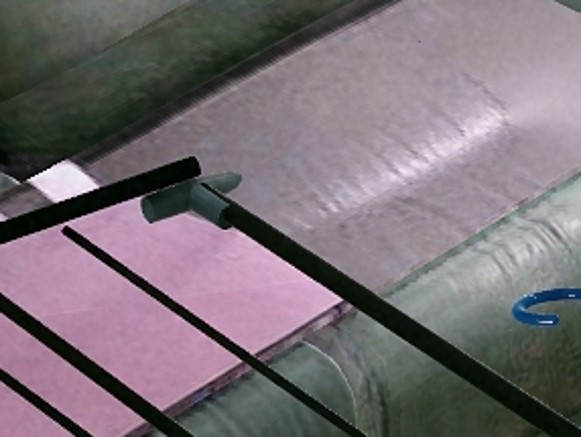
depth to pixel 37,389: 3.41 m.
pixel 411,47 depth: 3.83 m.
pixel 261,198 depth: 3.63 m.
